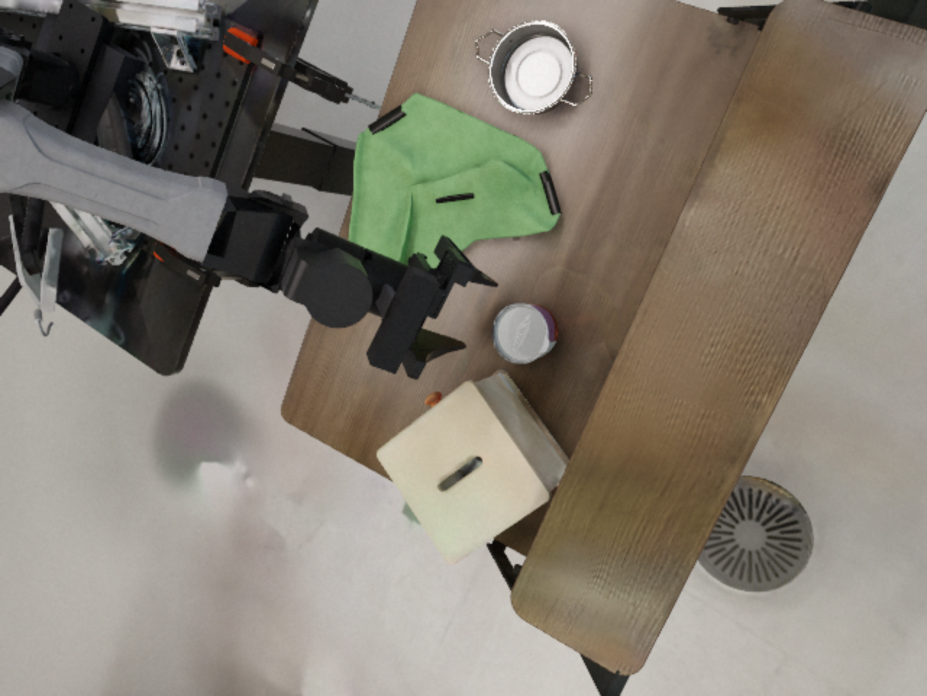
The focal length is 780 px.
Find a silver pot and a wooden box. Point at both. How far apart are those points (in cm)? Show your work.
Silver pot: at (549, 54), depth ≈ 85.6 cm
Wooden box: at (500, 442), depth ≈ 80.5 cm
Offset in the image plane ≈ 42.6 cm
Depth offset = 85.6 − 80.5 = 5.1 cm
Total distance = √(offset in the image plane² + depth offset²) = √(42.6² + 5.1²) = 42.9 cm
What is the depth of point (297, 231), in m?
0.687
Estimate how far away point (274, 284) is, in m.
0.707
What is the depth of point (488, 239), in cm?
90.4
